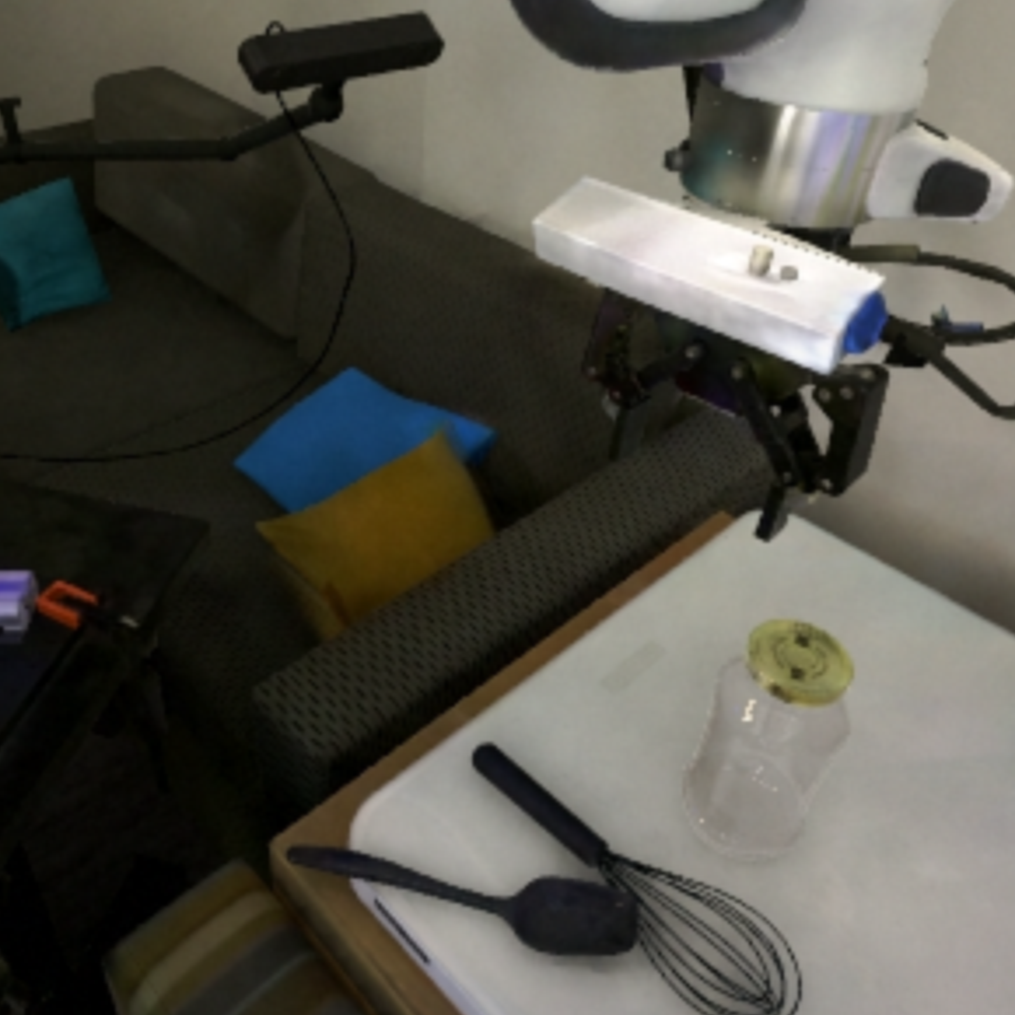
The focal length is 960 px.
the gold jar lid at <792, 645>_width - 7 centimeters
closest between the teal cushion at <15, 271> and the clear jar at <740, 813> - the clear jar
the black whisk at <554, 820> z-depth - 68 centimeters
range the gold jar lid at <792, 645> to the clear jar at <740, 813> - 13 centimeters
